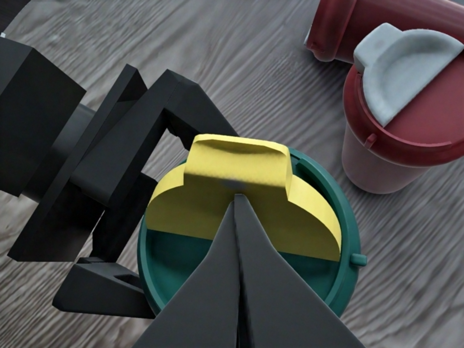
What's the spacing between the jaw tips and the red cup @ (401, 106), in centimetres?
About 15.4 centimetres
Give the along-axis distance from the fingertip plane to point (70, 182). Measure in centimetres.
About 5.4 centimetres
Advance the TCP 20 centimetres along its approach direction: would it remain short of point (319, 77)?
Yep
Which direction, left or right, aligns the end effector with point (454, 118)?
Right
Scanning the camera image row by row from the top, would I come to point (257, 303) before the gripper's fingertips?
Nope
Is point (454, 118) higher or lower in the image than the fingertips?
Higher
